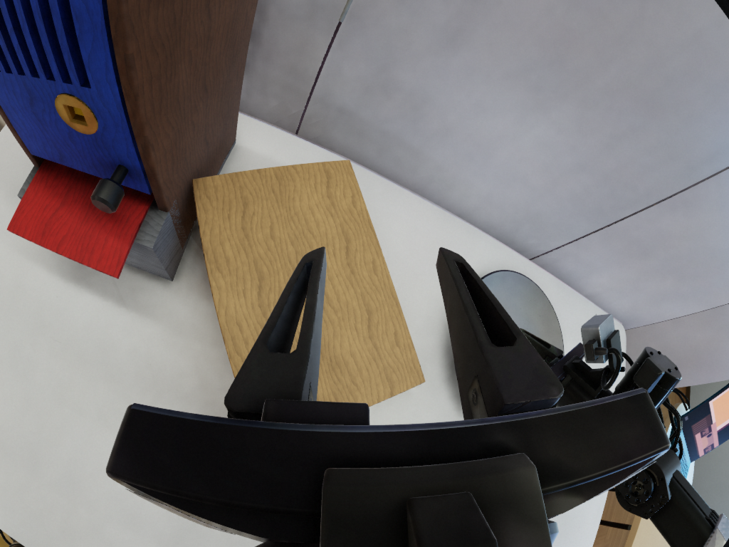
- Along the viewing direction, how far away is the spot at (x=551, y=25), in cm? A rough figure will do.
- roughly 18 cm
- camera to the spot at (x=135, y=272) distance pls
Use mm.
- roughly 276 mm
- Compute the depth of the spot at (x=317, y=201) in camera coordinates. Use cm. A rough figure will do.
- roughly 28 cm
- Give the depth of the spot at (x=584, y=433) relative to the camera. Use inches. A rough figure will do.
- roughly 2 in
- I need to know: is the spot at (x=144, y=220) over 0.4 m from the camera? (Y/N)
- N
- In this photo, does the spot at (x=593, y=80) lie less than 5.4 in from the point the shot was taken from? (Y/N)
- N
